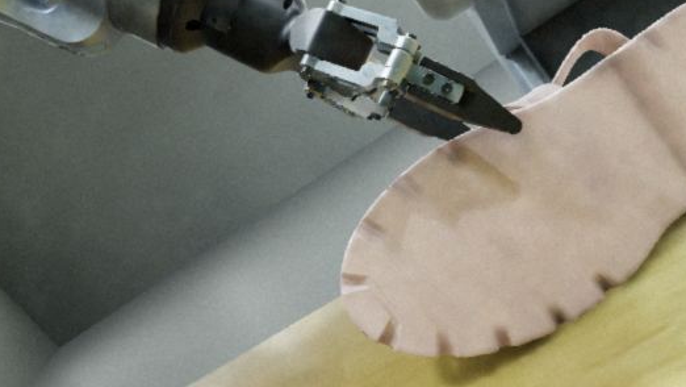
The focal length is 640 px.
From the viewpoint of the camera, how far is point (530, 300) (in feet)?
1.130

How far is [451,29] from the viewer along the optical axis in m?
2.247

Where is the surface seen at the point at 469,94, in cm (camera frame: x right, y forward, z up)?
(6.2, 31.6, 4.9)

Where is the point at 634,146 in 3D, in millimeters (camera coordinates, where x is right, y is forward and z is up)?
(158, 353, 26)

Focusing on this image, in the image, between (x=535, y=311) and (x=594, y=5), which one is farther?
(x=594, y=5)

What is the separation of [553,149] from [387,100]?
0.361ft

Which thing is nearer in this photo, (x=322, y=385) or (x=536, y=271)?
(x=536, y=271)

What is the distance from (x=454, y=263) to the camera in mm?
345

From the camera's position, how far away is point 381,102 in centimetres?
40.5

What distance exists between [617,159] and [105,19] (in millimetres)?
288

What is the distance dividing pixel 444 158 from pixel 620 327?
118 millimetres

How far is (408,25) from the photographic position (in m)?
2.251

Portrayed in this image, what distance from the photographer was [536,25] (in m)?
0.617

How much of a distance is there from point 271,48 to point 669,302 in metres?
0.235

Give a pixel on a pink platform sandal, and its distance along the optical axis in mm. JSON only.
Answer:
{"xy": [648, 154], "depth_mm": 353}

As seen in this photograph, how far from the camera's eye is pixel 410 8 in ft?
7.305

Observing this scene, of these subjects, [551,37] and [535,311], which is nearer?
[535,311]

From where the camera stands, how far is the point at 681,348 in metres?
0.291
